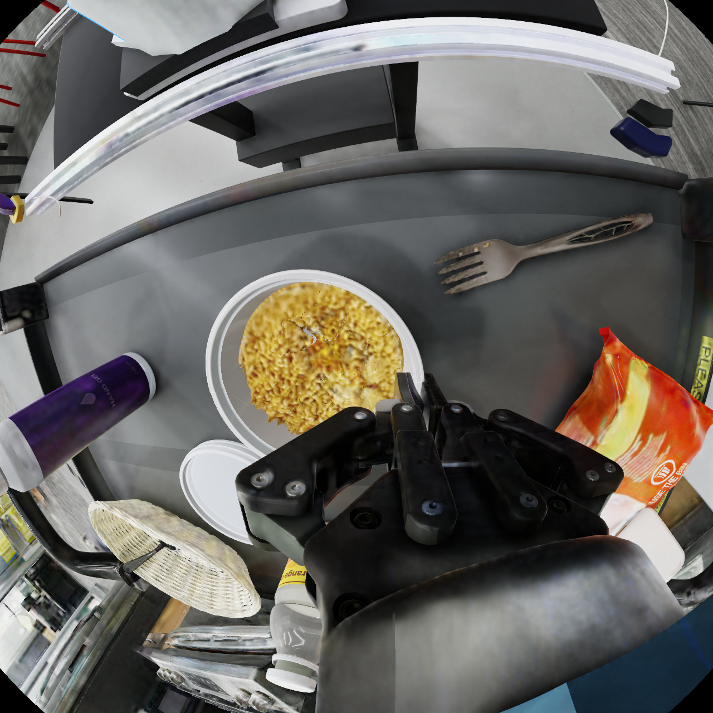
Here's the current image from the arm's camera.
(1) What's the distance to the spot at pixel column 351, row 236 from the camera position? Report lengths in centimeters.
Solution: The spot at pixel column 351, row 236 lies at roughly 18.5 cm from the camera.
(2) Is the fork at column 497, row 255 less than 34 cm away from where the picture was taken? Write 1 for yes and 0 for no.
Solution: 1
(3) farther from camera: the purple pump bottle at column 102, row 395 or the beige woven basket at column 156, row 527?
Solution: Looking at the purple pump bottle at column 102, row 395 and the beige woven basket at column 156, row 527, the one further back is the beige woven basket.
(4) Which one is deeper in the image, the spot at pixel column 228, row 18 or the spot at pixel column 142, row 78?
Solution: Of the spot at pixel column 142, row 78 and the spot at pixel column 228, row 18, the camera is farther from the spot at pixel column 142, row 78.
(5) distance from camera to the round plastic container at column 266, row 437? Report lengths in centimeters.
Solution: The distance between the camera and the round plastic container at column 266, row 437 comes out to 19.2 cm.
(6) Work out how far the spot at pixel column 371, row 276 is from the beige woven basket at column 156, row 527. Report lengths in centimeters.
Solution: The real-world distance between the spot at pixel column 371, row 276 and the beige woven basket at column 156, row 527 is approximately 30.9 cm.
(7) The spot at pixel column 371, row 276 is less than 30 cm from camera, true? Write 1 for yes and 0 for no.
Solution: 1
(8) For this image, is the camera closer to the spot at pixel column 604, row 564 or not, when compared with the spot at pixel column 123, row 438? Write 1 for yes and 0 for no.
Solution: 1
